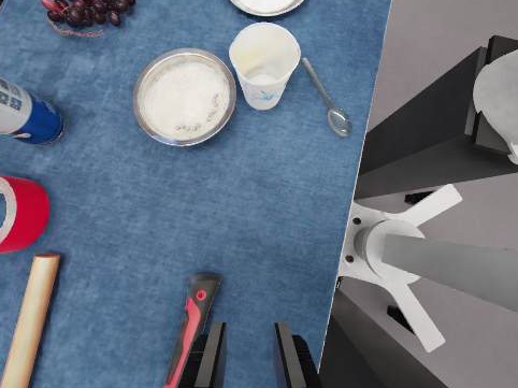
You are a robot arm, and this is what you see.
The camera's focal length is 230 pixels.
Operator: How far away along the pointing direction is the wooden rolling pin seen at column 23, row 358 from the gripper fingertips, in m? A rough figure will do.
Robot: Around 0.16 m to go.
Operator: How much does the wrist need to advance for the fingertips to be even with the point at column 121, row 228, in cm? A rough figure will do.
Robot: Around 21 cm to go.
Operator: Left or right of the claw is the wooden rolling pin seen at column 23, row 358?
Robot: left
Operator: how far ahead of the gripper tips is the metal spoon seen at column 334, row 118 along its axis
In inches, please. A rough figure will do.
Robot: It's 9 in.
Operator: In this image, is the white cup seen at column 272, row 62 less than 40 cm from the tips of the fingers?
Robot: yes
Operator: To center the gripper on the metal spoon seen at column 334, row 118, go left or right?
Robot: Right, as far as I can tell.
